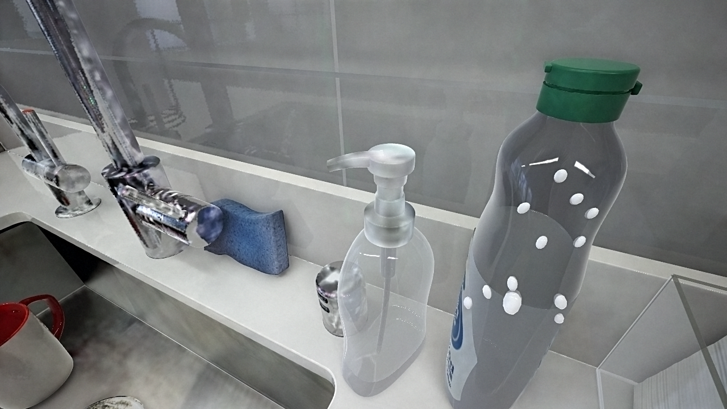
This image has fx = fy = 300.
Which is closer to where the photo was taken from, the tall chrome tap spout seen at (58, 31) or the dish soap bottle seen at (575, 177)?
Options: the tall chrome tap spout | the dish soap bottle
the dish soap bottle
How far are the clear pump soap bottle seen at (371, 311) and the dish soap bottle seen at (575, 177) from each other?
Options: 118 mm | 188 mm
118 mm
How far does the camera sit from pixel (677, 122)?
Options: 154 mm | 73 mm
154 mm
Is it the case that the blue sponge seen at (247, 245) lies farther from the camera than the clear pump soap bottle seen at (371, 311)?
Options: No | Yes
Yes
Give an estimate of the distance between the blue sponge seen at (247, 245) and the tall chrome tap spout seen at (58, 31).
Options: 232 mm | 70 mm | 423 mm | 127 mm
232 mm
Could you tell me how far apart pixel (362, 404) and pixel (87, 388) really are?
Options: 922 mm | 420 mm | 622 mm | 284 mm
420 mm
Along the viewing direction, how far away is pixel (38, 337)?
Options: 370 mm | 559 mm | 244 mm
370 mm
